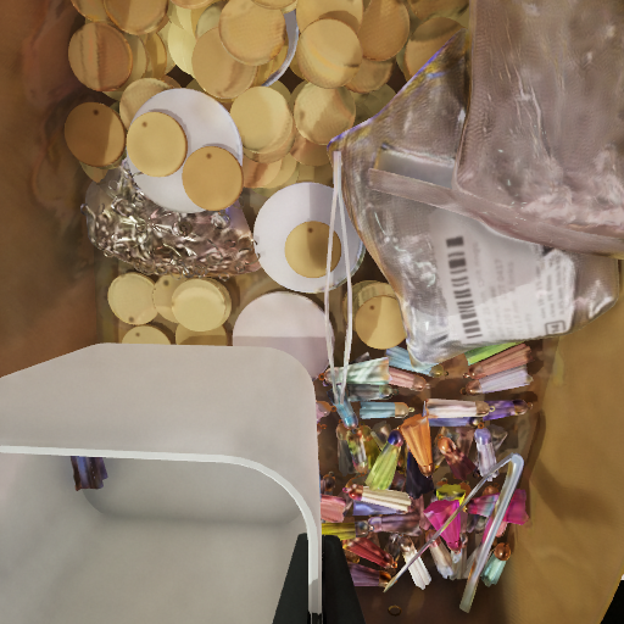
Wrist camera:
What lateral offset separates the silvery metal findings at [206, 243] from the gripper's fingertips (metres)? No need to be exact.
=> Left: 0.05 meters.
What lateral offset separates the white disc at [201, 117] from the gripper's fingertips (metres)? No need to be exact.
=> Left: 0.05 meters.
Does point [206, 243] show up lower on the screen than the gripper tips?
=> No.
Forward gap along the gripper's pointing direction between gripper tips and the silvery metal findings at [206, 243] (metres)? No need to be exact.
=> Roughly 0.15 meters.
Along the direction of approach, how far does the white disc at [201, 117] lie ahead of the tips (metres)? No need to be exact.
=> Roughly 0.16 meters.
